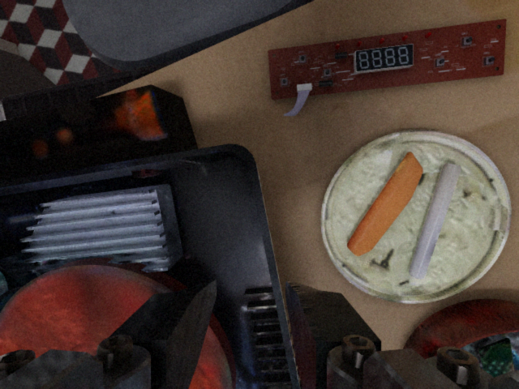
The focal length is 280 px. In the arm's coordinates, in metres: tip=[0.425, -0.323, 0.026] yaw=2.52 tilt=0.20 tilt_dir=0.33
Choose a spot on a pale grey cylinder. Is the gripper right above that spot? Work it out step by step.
Pale grey cylinder: pixel (441, 204)
Going straight down, the gripper lands at: (264, 242)
Error right in the image ≈ 0.136 m
Error up in the image ≈ 0.009 m
Image right, in the arm's axes = (cos(yaw), sin(yaw)) = (cos(2.52), sin(2.52)) = (-0.813, 0.582)
Image up, in the arm's axes = (-sin(yaw), cos(yaw)) = (-0.582, -0.813)
Move = error right * image right + error up * image up = 0.136 * (-0.813, 0.582) + 0.009 * (-0.582, -0.813) = (-0.116, 0.072) m
Goal = tip + move = (0.425, -0.323) + (-0.116, 0.072) = (0.309, -0.251) m
Length of the move = sqrt((-0.116)^2 + 0.072^2) = 0.137 m
Lined up (within 0.02 m)? 0.137 >= 0.02, so no
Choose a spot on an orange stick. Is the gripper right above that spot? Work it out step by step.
Orange stick: pixel (383, 203)
Going straight down, the gripper lands at: (264, 242)
Error right in the image ≈ 0.091 m
Error up in the image ≈ 0.009 m
Image right, in the arm's axes = (cos(yaw), sin(yaw)) = (cos(2.52), sin(2.52)) = (-0.813, 0.582)
Image up, in the arm's axes = (-sin(yaw), cos(yaw)) = (-0.582, -0.813)
Move = error right * image right + error up * image up = 0.091 * (-0.813, 0.582) + 0.009 * (-0.582, -0.813) = (-0.079, 0.046) m
Goal = tip + move = (0.425, -0.323) + (-0.079, 0.046) = (0.346, -0.277) m
Length of the move = sqrt((-0.079)^2 + 0.046^2) = 0.091 m
Lined up (within 0.02 m)? 0.091 >= 0.02, so no
